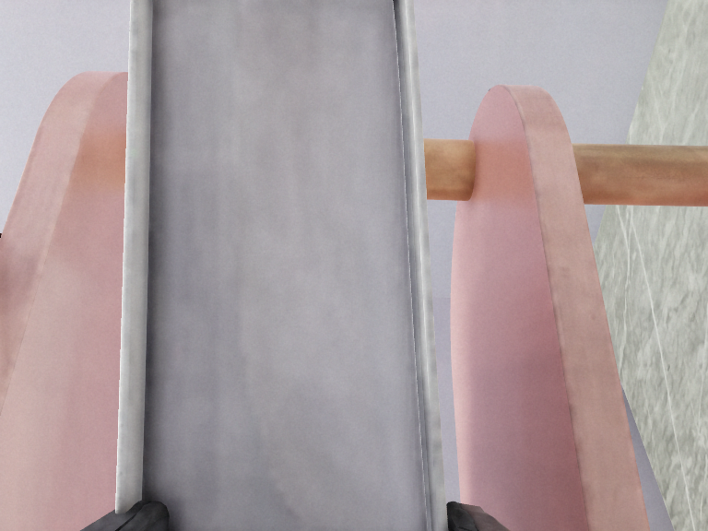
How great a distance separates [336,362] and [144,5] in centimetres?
6.1

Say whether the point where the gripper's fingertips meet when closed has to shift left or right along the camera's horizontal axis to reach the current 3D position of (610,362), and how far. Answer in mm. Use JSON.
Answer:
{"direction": "right", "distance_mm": 78}

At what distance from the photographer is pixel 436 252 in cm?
76.3

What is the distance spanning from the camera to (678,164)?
0.349 metres

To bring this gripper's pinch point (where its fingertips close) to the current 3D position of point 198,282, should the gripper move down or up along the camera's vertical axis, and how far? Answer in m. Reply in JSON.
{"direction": "up", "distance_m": 0.029}

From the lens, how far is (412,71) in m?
0.105

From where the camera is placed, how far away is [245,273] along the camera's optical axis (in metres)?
0.106

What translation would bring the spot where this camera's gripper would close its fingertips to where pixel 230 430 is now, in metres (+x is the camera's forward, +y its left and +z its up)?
(0.001, 0.011, 0.009)

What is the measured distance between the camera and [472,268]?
1.143 feet

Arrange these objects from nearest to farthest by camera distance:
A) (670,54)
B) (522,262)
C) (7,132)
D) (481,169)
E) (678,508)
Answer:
(522,262), (481,169), (678,508), (670,54), (7,132)

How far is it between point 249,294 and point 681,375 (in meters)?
0.521

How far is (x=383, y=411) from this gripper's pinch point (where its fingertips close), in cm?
1.5

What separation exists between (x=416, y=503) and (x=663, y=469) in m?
0.545

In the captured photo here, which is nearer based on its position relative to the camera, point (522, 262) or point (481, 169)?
point (522, 262)

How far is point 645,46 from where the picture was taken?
2.025ft

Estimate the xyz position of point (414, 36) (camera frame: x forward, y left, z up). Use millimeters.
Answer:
(106, -9, 33)

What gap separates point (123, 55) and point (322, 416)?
23.51 inches

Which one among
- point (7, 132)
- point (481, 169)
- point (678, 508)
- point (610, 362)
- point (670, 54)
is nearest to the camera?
point (610, 362)

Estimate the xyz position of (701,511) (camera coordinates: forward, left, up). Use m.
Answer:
(0.515, -0.243, -0.172)

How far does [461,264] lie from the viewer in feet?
1.246

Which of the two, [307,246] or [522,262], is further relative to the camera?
[522,262]

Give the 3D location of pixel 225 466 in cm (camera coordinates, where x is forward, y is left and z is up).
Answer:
(10.0, 1.7, -2.7)

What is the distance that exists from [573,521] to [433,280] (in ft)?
1.962

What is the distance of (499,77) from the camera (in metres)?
0.637

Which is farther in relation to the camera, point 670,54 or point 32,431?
point 670,54

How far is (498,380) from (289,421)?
0.198m

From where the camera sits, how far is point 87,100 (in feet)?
0.856
